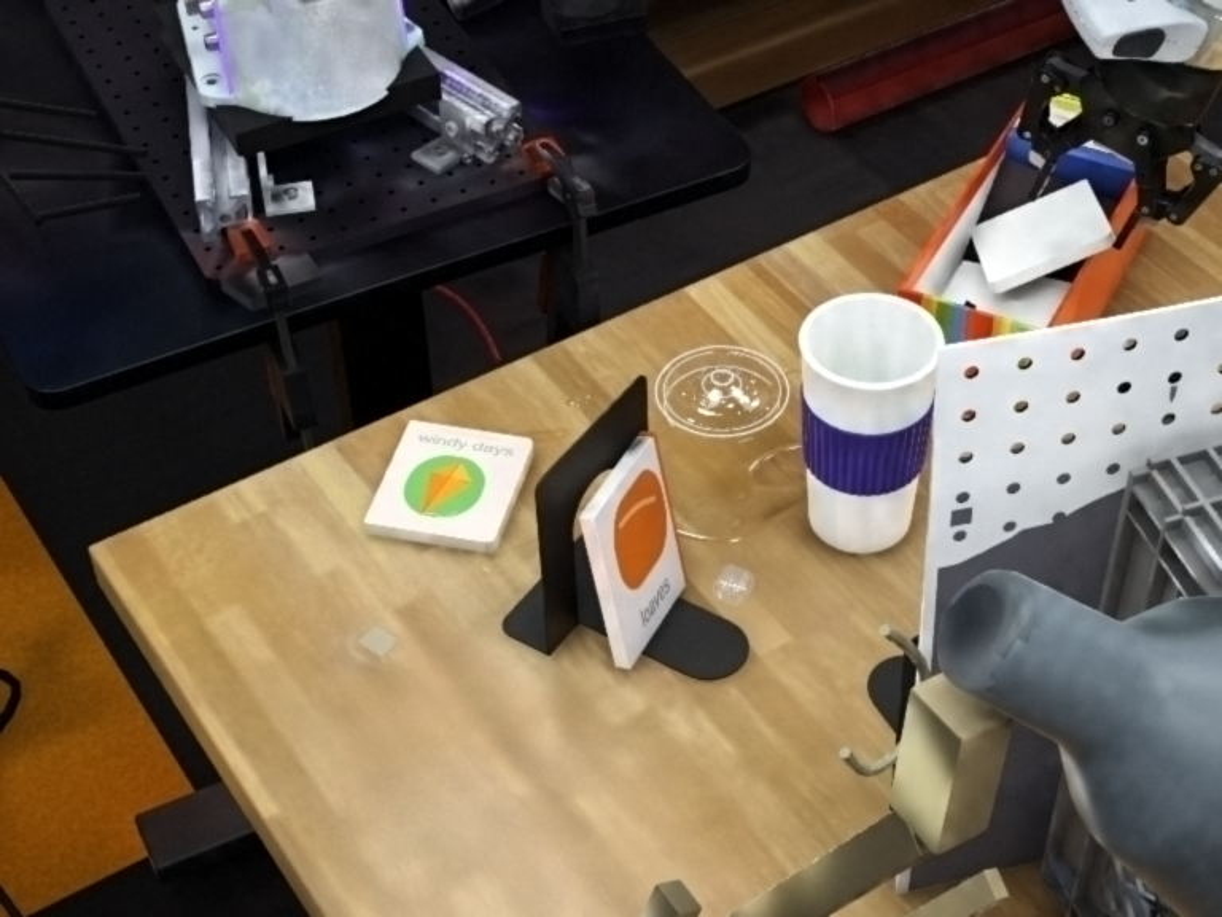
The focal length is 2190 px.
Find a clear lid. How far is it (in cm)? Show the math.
Pixel: (732, 413)
Edges: (655, 394), (788, 394)
Size in pixels = 788 - 655 = 133 px
Physical size ≈ 9.4 cm
Distance from the camera = focal length × physical size / size in pixels = 2190 × 9.4 / 133 = 154.8 cm
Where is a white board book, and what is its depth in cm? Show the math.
Pixel: (441, 497)
Edges: (385, 475), (516, 497)
Size in pixels = √((516 - 385)² + (497 - 475)²) = 133 px
Physical size ≈ 9.3 cm
Distance from the camera = focal length × physical size / size in pixels = 2190 × 9.3 / 133 = 153.1 cm
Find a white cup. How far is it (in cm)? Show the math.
Pixel: (861, 422)
Edges: (871, 292), (871, 552)
Size in pixels = 552 - 292 = 260 px
Physical size ≈ 17.4 cm
Distance from the camera = focal length × physical size / size in pixels = 2190 × 17.4 / 260 = 146.6 cm
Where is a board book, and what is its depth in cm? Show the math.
Pixel: (1019, 233)
Edges: (980, 262), (1102, 211)
Size in pixels = √((1102 - 980)² + (262 - 211)²) = 132 px
Physical size ≈ 9.1 cm
Distance from the camera = focal length × physical size / size in pixels = 2190 × 9.1 / 132 = 151.0 cm
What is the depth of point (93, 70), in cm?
184.5
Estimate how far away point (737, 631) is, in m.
1.396
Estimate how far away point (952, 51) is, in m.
3.007
